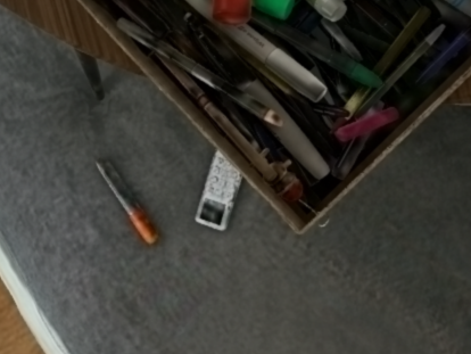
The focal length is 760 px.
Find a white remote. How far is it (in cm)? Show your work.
Location: (215, 186)
Opposite edges: (205, 185), (236, 195)
Apparent span = √((236 - 205)² + (195 - 185)²) = 33 px
Real span ≈ 4.6 cm
Distance from the camera = focal length × real span / apparent span = 760 × 4.6 / 33 = 105.9 cm
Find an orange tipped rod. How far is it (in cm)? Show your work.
Location: (131, 208)
Opposite edges: (99, 158), (135, 212)
Apparent span = √((135 - 99)² + (212 - 158)²) = 65 px
Real span ≈ 9.2 cm
Distance from the camera = focal length × real span / apparent span = 760 × 9.2 / 65 = 107.6 cm
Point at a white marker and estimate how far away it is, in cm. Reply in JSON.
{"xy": [263, 47], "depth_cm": 51.7}
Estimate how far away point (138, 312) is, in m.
1.063
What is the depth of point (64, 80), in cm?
113.2
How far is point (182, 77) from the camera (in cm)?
51.9
